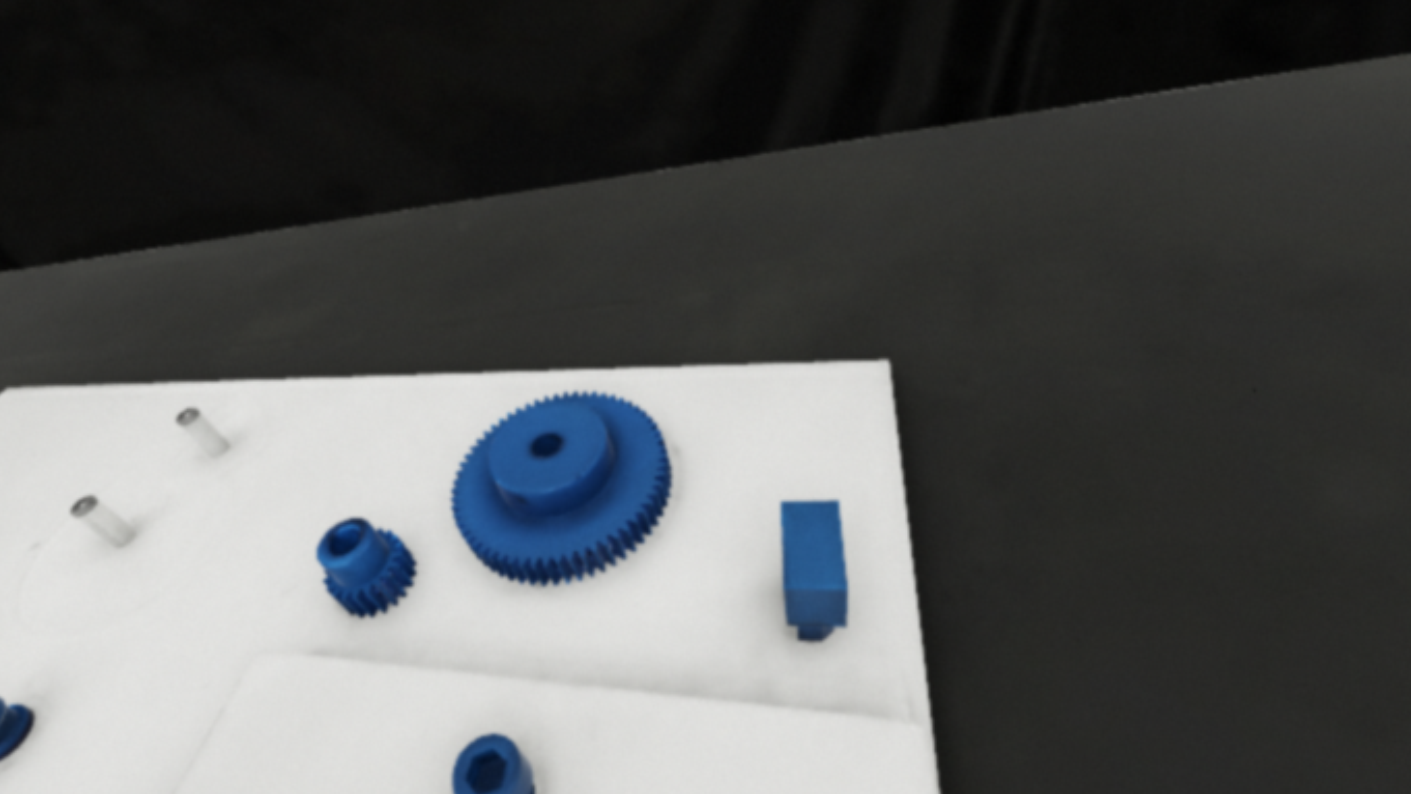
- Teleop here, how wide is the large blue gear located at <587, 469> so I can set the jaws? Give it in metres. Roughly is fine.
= 0.06
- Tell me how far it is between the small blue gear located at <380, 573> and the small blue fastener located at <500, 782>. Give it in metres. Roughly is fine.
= 0.07
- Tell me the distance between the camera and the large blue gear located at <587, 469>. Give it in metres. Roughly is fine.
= 0.17
